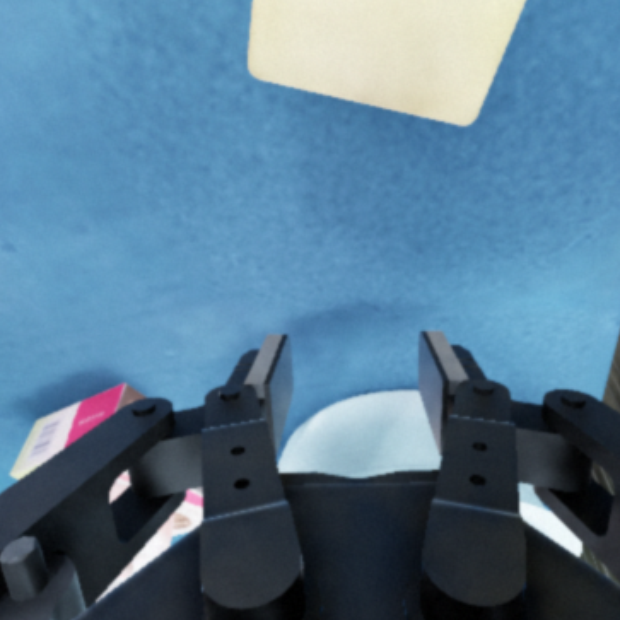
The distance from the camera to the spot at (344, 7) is 0.124 metres.
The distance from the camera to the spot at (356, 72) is 0.135 metres.
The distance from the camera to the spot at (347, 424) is 0.334 metres.
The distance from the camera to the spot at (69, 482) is 0.087 metres.
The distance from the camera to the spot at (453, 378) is 0.117 metres.
